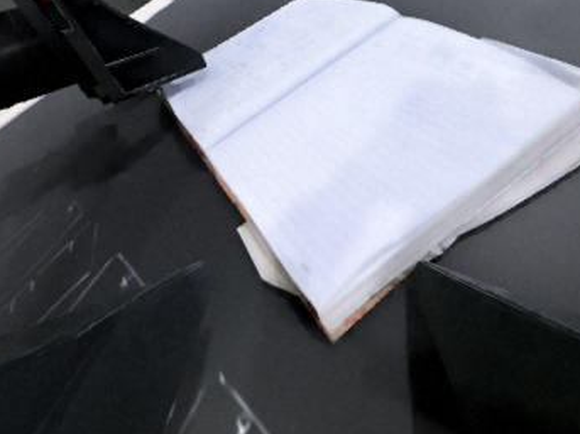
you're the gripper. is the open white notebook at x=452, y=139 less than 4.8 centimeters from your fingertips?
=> No.
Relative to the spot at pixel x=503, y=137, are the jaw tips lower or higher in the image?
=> Lower.
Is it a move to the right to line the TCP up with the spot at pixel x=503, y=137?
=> Yes.
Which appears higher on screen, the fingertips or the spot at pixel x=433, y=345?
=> The fingertips.
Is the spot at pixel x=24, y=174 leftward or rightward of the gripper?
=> left
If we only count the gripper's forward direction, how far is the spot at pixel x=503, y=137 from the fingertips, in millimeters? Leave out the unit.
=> 55
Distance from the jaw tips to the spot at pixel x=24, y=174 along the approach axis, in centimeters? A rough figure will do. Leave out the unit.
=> 17
